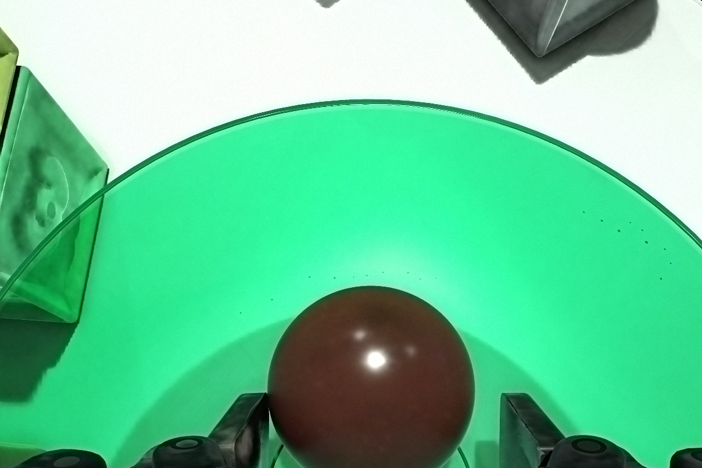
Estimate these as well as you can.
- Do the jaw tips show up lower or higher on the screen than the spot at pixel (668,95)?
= lower
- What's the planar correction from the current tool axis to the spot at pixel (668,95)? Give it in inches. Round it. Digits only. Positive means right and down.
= [4, -4]
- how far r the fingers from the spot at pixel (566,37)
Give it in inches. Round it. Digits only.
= 6
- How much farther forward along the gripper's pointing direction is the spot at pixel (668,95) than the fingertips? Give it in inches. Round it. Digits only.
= 3
